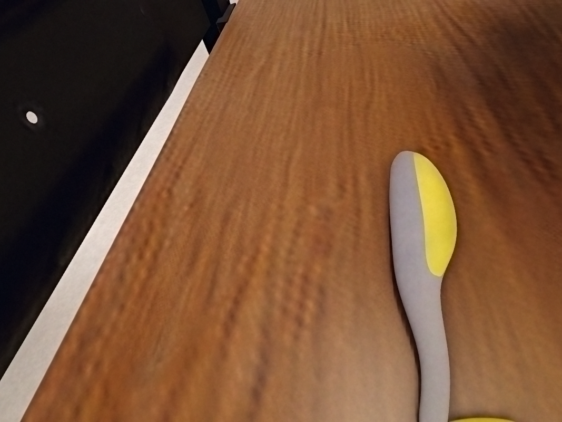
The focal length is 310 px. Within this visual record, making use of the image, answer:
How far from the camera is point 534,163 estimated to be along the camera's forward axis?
0.382 feet

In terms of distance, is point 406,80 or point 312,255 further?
point 406,80

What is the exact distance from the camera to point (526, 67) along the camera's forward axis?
0.152 metres

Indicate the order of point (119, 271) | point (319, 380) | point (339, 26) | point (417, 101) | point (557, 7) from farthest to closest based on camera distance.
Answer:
point (339, 26) → point (557, 7) → point (417, 101) → point (119, 271) → point (319, 380)

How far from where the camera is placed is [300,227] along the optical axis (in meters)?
0.125

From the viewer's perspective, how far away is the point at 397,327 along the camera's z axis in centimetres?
9.3

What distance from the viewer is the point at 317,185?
13.8 centimetres

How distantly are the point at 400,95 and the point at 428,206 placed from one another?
0.091 m

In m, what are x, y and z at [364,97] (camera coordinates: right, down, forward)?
(0.046, -0.062, 0.171)

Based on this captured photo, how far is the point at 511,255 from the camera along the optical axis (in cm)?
9.7

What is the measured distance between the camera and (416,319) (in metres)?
0.081

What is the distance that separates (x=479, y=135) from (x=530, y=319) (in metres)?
0.079

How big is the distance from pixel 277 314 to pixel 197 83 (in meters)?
0.200

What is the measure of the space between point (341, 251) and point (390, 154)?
54 mm

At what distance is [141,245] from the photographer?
0.467 ft

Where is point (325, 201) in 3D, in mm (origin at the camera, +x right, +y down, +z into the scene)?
(19, -4, 131)

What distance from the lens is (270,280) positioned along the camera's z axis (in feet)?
0.373

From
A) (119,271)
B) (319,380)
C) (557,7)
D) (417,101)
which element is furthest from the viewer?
(557,7)

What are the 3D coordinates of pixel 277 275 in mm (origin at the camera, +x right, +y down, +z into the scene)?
(-1, 24, 114)

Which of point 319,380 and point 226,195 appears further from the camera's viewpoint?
point 226,195

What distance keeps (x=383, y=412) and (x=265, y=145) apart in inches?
5.02

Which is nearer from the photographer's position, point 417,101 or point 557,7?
point 417,101

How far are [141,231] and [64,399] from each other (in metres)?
0.070
